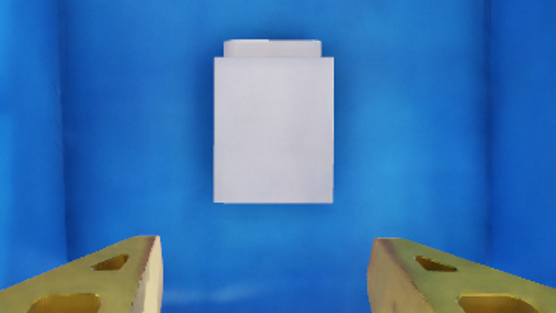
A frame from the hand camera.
Give me the width of the small white toy brick seen at column 278, row 85, please. [meters] Tell me briefly.
0.031 meters
Checking: how far is the small white toy brick seen at column 278, row 85 from my camera right now? [meters] Tell me briefly.
Somewhere near 0.134 meters.
